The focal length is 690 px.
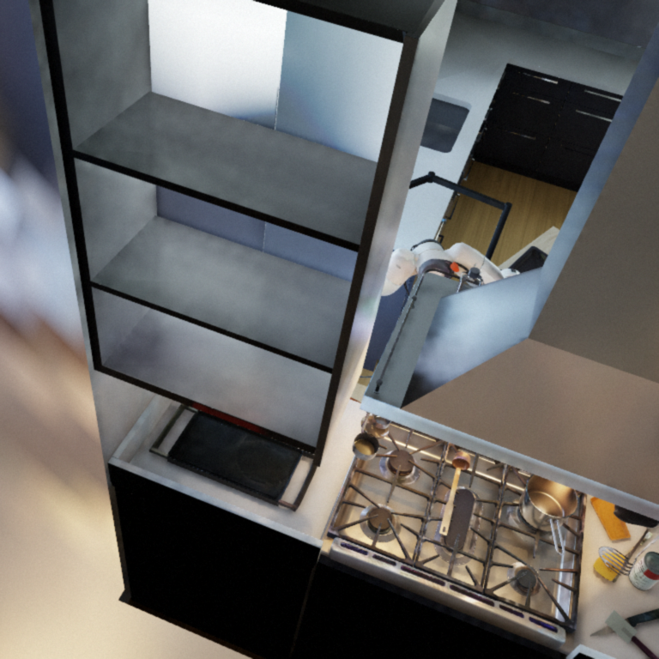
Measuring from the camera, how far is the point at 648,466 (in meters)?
1.34

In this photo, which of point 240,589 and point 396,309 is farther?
point 396,309

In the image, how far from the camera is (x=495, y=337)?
1.34 meters

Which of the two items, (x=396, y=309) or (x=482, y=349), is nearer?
(x=482, y=349)

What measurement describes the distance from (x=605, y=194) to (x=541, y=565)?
5.065ft

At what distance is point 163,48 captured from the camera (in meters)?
1.46

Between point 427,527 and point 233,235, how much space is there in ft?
3.81

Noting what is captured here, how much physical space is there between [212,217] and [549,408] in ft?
3.04

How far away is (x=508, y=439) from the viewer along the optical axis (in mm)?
1427

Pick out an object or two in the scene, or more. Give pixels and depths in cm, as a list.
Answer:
- stainless steel saucepan [539,496]: 228.4 cm

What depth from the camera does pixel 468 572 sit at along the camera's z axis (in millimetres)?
2067

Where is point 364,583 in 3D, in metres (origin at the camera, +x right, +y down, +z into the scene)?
(0.106, 0.777, 2.093)

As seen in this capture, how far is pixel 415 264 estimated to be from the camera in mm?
2403

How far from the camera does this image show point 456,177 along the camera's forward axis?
371.3 centimetres

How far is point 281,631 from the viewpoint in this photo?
2.48 m

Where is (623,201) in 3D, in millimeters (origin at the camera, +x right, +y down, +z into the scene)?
(435, -190, 1014)

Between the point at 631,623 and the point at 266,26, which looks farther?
the point at 631,623

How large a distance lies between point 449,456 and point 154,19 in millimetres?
1681
